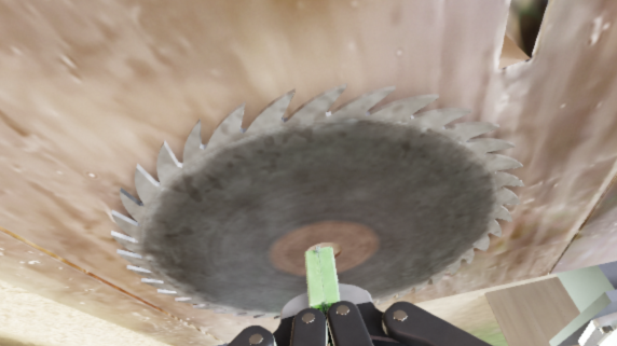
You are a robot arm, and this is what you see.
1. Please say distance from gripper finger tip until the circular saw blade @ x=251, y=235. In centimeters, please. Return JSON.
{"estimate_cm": 7.1}
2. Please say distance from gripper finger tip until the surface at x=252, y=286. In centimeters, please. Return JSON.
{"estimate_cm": 13.4}
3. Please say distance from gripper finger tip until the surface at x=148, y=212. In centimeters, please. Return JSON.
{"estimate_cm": 10.3}
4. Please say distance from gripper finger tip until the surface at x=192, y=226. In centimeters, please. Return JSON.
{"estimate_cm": 8.9}
